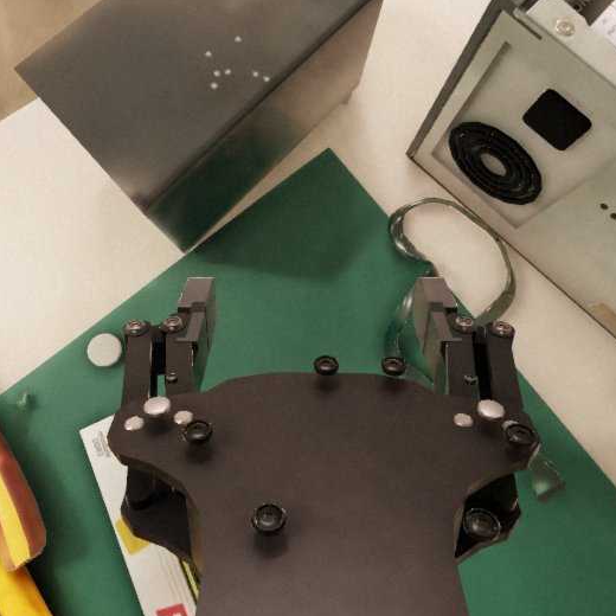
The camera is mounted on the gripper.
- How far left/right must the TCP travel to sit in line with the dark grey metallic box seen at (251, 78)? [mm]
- left 28 mm
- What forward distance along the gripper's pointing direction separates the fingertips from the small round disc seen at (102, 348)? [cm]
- approximately 12.5 cm
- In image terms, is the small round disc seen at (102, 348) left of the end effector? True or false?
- true
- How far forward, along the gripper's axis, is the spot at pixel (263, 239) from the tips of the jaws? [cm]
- approximately 18.0 cm
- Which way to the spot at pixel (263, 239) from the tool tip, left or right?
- left
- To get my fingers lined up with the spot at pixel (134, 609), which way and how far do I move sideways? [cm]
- left 9.7 cm
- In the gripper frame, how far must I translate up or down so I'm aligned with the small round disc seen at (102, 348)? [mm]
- down 118 mm
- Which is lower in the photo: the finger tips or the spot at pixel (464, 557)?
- the spot at pixel (464, 557)
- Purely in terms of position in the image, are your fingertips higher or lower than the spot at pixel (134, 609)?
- higher
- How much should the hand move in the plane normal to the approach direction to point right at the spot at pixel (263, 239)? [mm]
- left 29 mm; down 72 mm
